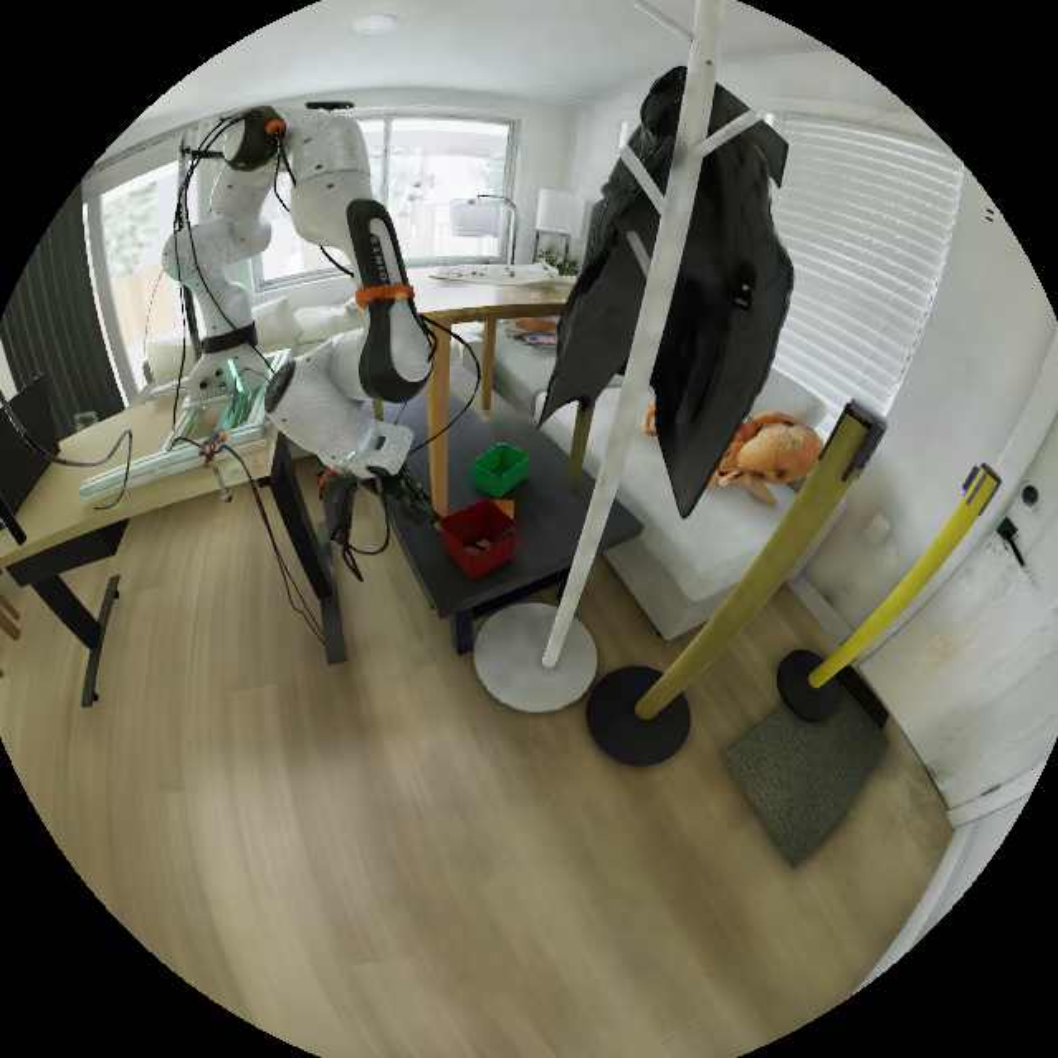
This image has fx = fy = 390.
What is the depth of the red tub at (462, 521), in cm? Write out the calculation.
Actual size ≈ 16.6 cm
Edge pixels: (448, 553), (514, 520)
Size in the image = sqrt((514 - 448)^2 + (553 - 520)^2) = 74 px
Distance from the camera = focal length * actual size / size in the image = 390 * 16.6 / 74 = 87.5 cm
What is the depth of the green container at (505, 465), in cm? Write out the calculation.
Actual size ≈ 14.0 cm
Edge pixels: (477, 458), (522, 480)
Size in the image = sqrt((522 - 477)^2 + (480 - 458)^2) = 50 px
Distance from the camera = focal length * actual size / size in the image = 390 * 14.0 / 50 = 109.2 cm
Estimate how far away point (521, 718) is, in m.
1.018
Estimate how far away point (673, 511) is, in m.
1.065
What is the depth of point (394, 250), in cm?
35.0
